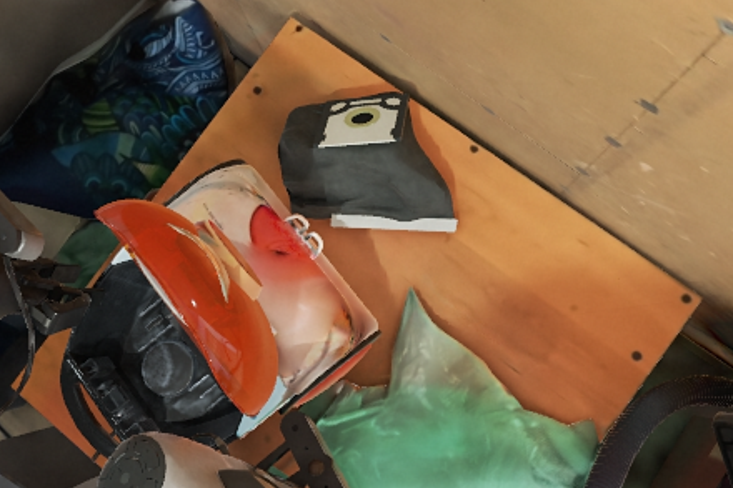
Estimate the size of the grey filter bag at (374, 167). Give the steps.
Real size: about 16.8 cm
Edge pixels: (283, 182), (429, 159)
Size in the image = sqrt((429 - 283)^2 + (182 - 159)^2) = 148 px
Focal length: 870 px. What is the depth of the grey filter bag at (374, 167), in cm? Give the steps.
Depth = focal length * real size / size in the image = 870 * 16.8 / 148 = 98.8 cm
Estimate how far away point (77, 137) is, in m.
1.714
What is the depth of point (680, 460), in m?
1.057
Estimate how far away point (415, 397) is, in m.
0.970
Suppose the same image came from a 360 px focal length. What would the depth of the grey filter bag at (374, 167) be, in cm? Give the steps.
Depth = focal length * real size / size in the image = 360 * 16.8 / 148 = 40.9 cm
